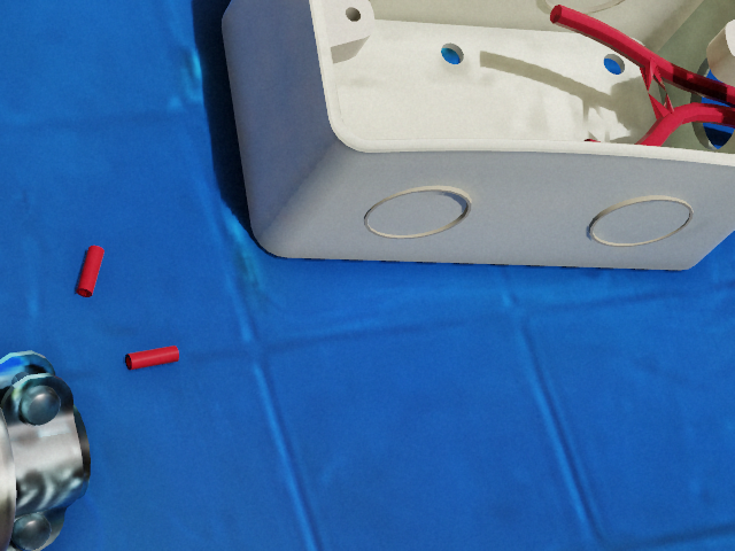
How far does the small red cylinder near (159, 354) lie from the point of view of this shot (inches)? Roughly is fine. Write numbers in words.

Twenty inches

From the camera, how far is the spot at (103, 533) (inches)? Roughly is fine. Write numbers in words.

Nineteen inches

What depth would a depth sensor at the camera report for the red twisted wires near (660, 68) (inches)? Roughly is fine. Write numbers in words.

Twenty-two inches

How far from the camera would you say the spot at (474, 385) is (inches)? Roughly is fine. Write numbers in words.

Twenty-one inches

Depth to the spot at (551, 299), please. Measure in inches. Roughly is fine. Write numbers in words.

Twenty-two inches

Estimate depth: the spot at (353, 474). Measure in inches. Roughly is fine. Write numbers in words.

Twenty inches

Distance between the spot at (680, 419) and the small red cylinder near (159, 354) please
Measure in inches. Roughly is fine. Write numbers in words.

Four inches

